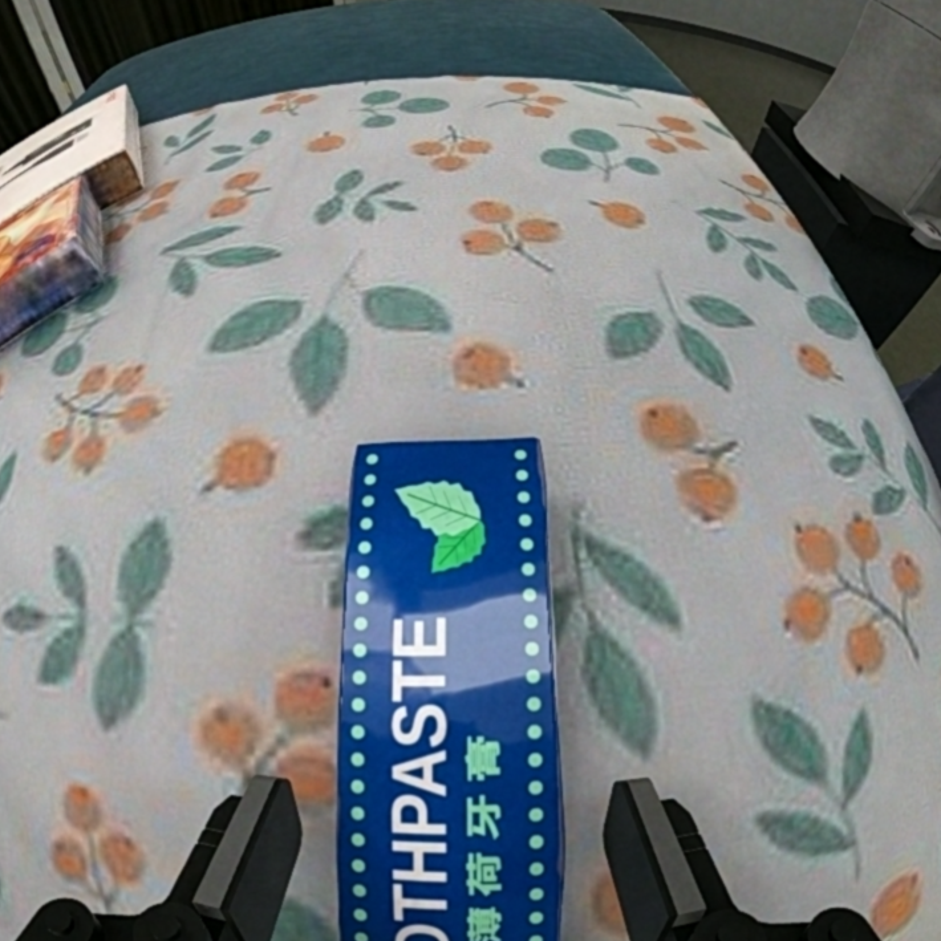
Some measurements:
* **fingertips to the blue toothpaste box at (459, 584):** 0.2 cm to the right; 3.9 cm up; 3.7 cm forward
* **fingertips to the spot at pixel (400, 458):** 1.5 cm to the left; 6.6 cm up; 6.1 cm forward
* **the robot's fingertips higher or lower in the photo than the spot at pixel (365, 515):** lower
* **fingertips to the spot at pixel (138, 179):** 21.8 cm to the left; 23.8 cm up; 22.4 cm forward
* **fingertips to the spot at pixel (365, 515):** 2.3 cm to the left; 5.3 cm up; 5.0 cm forward
